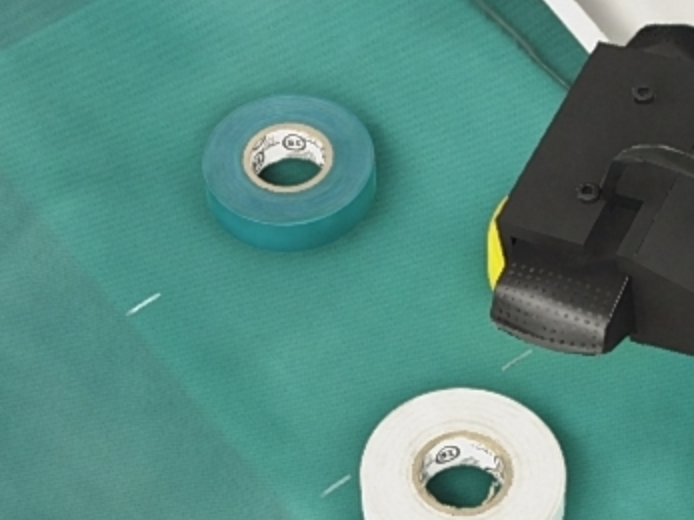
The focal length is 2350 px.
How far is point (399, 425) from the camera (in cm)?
89.6
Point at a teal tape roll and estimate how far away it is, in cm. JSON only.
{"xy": [259, 127], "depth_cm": 100.1}
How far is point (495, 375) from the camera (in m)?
0.93
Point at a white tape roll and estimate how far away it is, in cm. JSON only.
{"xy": [427, 445], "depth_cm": 88.9}
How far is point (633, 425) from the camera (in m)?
0.91
